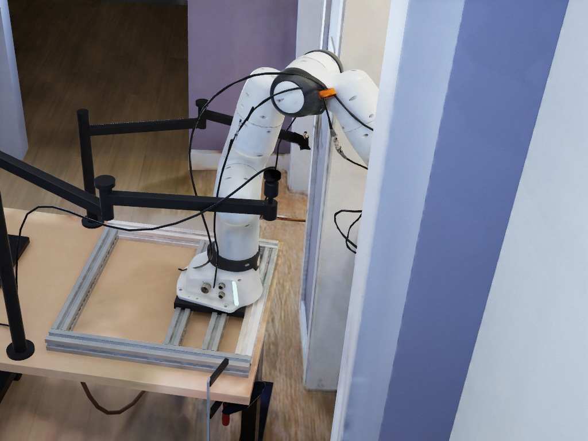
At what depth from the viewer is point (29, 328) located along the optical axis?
2027 millimetres

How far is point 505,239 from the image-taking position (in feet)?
4.055

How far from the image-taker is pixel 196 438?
2672mm

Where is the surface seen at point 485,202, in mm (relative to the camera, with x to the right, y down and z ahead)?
(285, -27, 1197)

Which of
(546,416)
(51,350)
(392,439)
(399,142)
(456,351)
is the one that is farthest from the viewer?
(51,350)

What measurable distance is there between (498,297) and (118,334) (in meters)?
1.096

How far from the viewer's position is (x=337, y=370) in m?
2.837

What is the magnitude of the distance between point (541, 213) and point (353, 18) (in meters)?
1.123

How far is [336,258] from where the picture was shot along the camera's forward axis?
2.537 metres

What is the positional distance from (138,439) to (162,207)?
1419mm

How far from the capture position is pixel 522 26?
1037mm

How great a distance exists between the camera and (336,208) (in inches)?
95.43

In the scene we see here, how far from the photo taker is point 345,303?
8.693ft

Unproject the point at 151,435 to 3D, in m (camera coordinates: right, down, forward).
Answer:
(-0.473, 0.713, 2.671)

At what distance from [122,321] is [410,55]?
4.136ft

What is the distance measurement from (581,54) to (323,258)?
5.279 feet

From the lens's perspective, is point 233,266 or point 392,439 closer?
point 392,439

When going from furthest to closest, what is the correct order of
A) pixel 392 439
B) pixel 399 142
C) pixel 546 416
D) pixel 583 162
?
pixel 392 439 > pixel 399 142 > pixel 546 416 > pixel 583 162

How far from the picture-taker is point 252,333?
200.3cm

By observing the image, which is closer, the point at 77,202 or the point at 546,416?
the point at 546,416

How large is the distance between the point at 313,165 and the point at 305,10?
0.918 meters

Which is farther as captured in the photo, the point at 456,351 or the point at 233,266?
the point at 233,266

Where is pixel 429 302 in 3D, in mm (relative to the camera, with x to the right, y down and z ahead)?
(220, 134, 1309)
